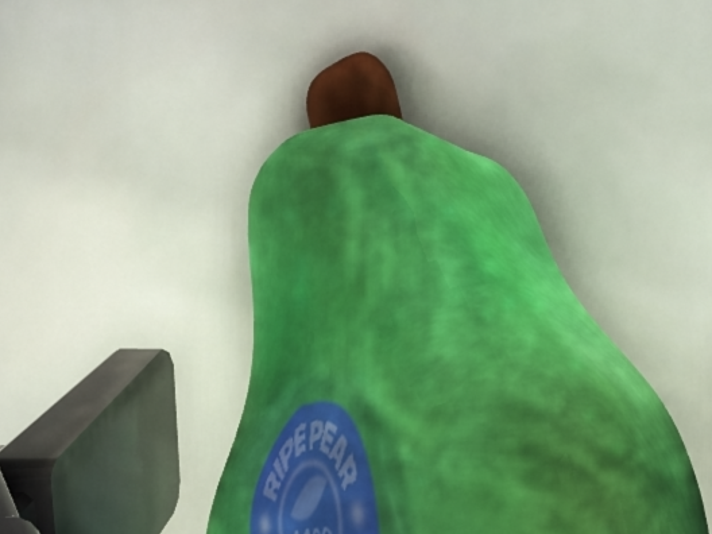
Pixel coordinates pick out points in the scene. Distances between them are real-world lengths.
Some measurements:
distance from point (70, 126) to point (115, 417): 67 millimeters
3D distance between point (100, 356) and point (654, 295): 92 millimeters
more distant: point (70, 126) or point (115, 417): Point (70, 126)
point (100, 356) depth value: 175 millimeters
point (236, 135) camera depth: 164 millimeters
